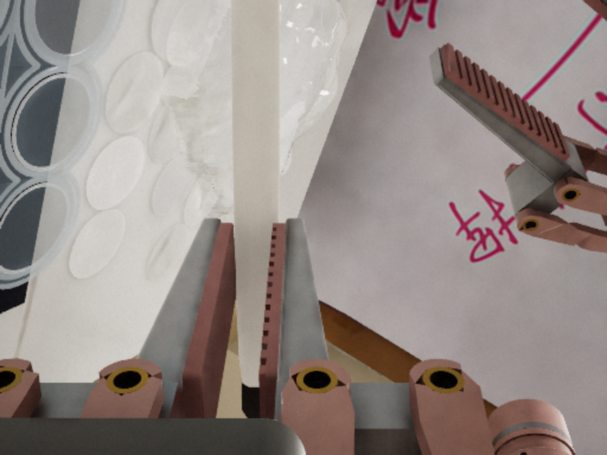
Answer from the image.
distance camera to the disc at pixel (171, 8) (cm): 40.5
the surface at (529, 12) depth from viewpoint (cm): 77.2
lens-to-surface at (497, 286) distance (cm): 86.3
